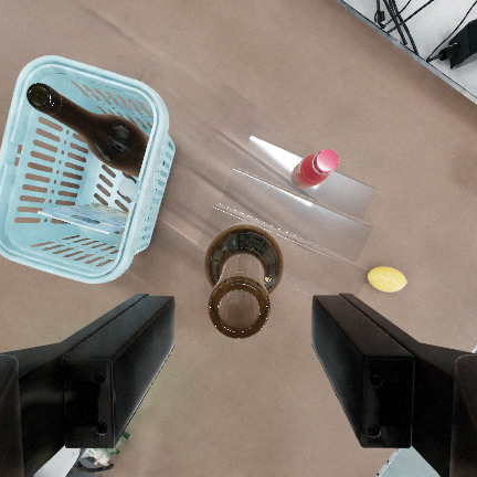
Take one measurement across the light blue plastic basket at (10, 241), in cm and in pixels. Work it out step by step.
True size ≈ 32.4 cm
Edge pixels: (52, 273), (108, 70)
Size in the image = √((108 − 52)² + (273 − 70)²) = 211 px
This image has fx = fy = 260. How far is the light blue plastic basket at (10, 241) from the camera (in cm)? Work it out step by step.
Distance = focal length × true size / size in the image = 260 × 32.4 / 211 = 39.9 cm
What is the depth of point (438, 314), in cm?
60.2
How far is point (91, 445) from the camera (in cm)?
5.4
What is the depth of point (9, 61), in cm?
56.3
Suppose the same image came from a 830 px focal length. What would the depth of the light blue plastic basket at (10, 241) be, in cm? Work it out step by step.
Distance = focal length × true size / size in the image = 830 × 32.4 / 211 = 127.5 cm
